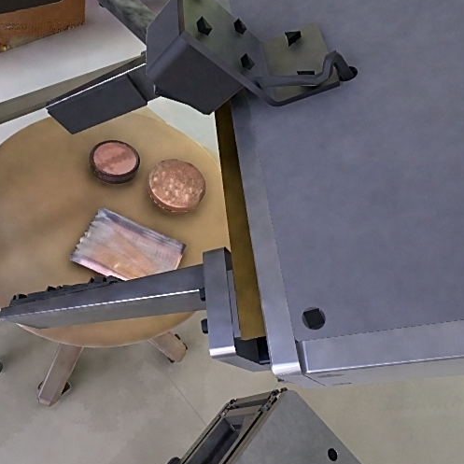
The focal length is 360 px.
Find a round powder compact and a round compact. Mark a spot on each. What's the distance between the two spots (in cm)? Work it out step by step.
Round powder compact: at (112, 153), depth ~ 43.9 cm
Round compact: at (171, 190), depth ~ 42.7 cm
Gap across the image ~ 8.5 cm
Depth gap = 43.9 - 42.7 = 1.2 cm
Straight-line distance = sqrt(gap across the image**2 + depth gap**2) = sqrt(8.5**2 + 1.2**2) = 8.6 cm
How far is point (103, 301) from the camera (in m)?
0.112
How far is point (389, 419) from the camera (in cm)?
77.7
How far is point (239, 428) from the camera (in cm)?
43.1
